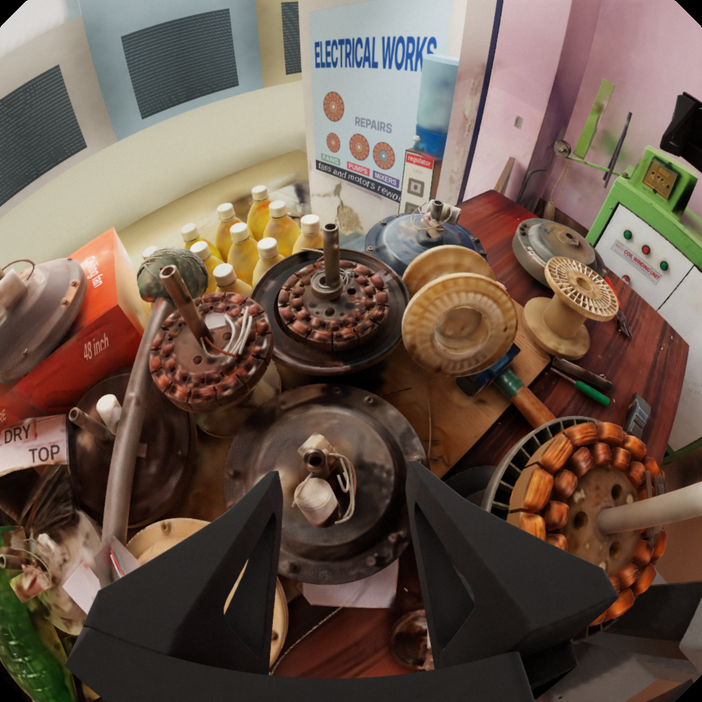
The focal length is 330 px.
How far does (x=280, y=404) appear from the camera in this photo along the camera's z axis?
0.31 meters

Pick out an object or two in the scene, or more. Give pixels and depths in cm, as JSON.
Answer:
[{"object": "cream plastic spool", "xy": [469, 323], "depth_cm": 34.5}, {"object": "grey motor cover", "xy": [53, 293], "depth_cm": 25.4}, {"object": "wound stator", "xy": [352, 293], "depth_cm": 36.7}]

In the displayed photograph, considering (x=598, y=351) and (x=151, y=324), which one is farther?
(x=598, y=351)

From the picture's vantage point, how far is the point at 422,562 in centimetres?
8.4

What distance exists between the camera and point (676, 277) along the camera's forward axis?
24.35 inches

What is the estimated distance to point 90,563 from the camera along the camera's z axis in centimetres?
20.6

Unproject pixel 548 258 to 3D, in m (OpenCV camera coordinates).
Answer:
(0.324, -0.152, 0.457)

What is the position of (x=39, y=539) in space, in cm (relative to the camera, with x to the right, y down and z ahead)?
(-31.6, 19.1, 18.5)

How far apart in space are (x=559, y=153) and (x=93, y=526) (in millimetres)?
1437

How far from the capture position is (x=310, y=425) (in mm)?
283

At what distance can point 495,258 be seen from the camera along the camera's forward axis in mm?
533

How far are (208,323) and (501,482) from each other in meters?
0.29

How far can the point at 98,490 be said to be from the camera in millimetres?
249

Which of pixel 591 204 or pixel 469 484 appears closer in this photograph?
pixel 469 484

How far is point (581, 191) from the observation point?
107.4cm

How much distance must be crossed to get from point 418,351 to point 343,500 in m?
0.17

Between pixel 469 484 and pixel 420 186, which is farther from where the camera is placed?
pixel 420 186

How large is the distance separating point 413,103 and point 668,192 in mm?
1376
